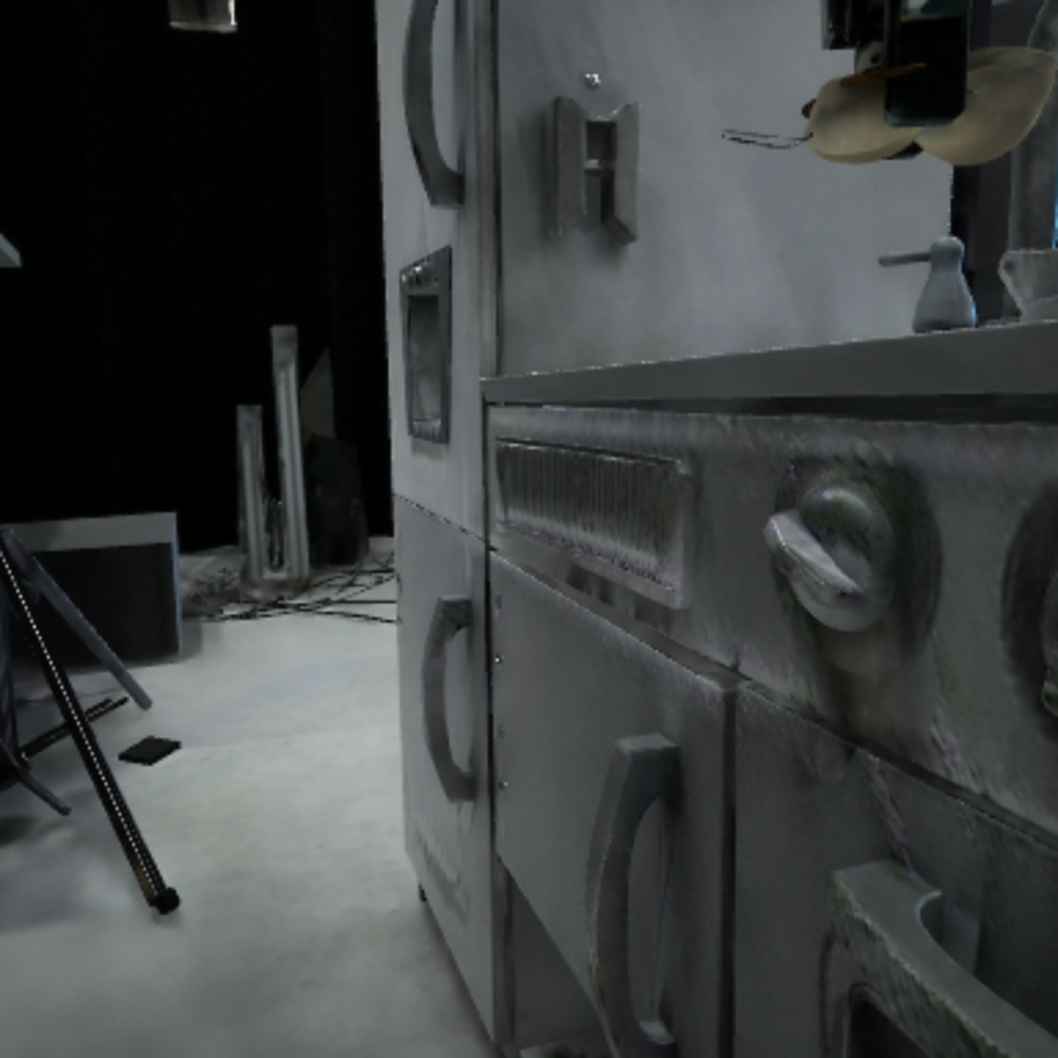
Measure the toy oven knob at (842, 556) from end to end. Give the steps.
True size ≈ 3.3 cm
Edge pixels: (804, 498), (881, 614)
Apparent size = √((881 - 804)² + (614 - 498)²) = 139 px
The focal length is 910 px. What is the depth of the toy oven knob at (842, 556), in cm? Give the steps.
Depth = focal length × true size / apparent size = 910 × 3.3 / 139 = 21.6 cm
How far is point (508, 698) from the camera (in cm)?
46.8
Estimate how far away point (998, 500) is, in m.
0.17
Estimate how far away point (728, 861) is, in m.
0.27
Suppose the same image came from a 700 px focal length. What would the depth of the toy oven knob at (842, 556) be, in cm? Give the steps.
Depth = focal length × true size / apparent size = 700 × 3.3 / 139 = 16.6 cm
